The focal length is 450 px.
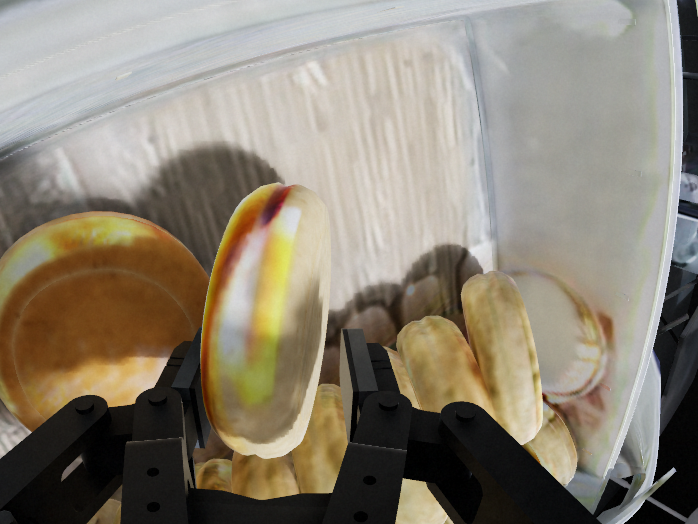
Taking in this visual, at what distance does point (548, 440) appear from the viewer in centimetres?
26.3

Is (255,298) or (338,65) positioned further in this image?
(338,65)

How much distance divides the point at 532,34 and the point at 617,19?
0.05 meters

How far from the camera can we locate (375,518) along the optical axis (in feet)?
0.23

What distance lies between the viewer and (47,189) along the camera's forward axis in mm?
135

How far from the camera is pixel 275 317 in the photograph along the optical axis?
0.11 meters

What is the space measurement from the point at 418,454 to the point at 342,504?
0.119ft

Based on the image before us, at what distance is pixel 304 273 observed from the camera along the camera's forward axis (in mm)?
120

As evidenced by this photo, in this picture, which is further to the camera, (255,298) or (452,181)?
(452,181)

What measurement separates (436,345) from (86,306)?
0.471ft

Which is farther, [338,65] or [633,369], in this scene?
[633,369]

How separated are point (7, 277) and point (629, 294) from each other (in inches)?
10.61

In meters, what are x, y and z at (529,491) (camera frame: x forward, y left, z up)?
(0.079, -0.037, -0.046)

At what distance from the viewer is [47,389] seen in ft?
0.42

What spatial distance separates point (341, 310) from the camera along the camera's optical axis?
22.5cm

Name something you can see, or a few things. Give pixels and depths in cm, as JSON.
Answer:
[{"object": "white crate", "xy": [581, 36], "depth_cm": 16.6}, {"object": "golden pastry", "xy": [258, 267], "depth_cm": 11.4}]

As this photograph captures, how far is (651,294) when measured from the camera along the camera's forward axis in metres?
0.19

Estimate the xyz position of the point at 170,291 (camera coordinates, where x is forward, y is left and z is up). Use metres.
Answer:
(0.144, 0.060, -0.010)
